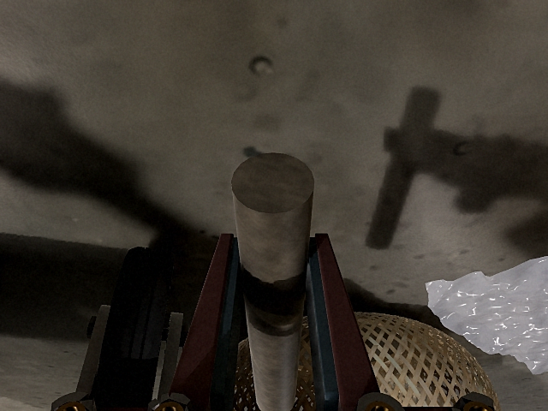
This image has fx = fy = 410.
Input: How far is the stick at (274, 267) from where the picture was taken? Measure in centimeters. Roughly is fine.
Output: 12 cm
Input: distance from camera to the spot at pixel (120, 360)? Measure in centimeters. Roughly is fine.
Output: 33 cm
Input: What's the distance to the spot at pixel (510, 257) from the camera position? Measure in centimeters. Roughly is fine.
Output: 49 cm
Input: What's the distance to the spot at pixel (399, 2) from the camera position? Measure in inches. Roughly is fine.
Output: 10 in
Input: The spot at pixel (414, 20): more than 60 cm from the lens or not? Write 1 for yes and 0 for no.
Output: 0
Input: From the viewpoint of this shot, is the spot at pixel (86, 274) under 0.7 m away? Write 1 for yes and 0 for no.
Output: 1
